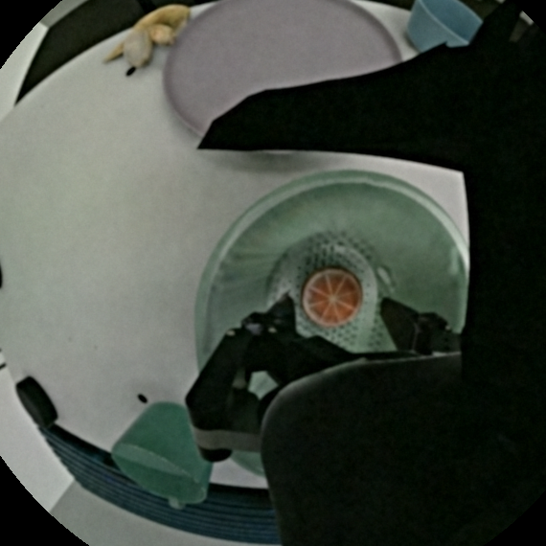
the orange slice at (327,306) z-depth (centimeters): 20.2
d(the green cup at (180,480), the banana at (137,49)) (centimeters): 54.3
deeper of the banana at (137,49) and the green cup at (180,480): green cup
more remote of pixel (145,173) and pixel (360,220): pixel (145,173)
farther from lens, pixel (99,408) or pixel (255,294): pixel (99,408)
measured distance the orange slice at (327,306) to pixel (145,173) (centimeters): 22.9
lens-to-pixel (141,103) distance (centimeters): 20.0
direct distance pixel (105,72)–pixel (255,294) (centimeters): 37.7
